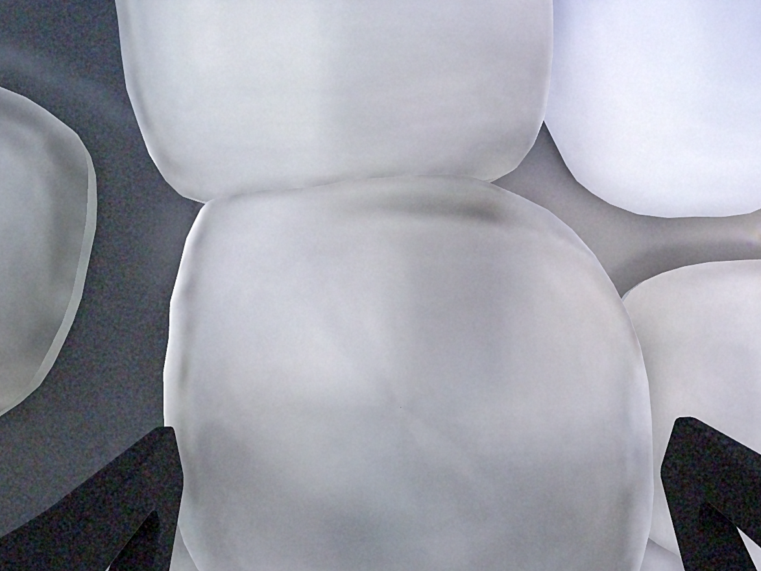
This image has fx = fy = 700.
The lateral move that lines the hand up with the spot at pixel (618,146) is 4.9 cm right.
Measured from the fingertips, the spot at pixel (647,122) is 9.4 cm away.
Measured sideways from the fingers, the position of the spot at pixel (463,152) is 0.9 cm right.
Relative to the camera, the spot at pixel (618,146) sits at a depth of 16.5 cm.
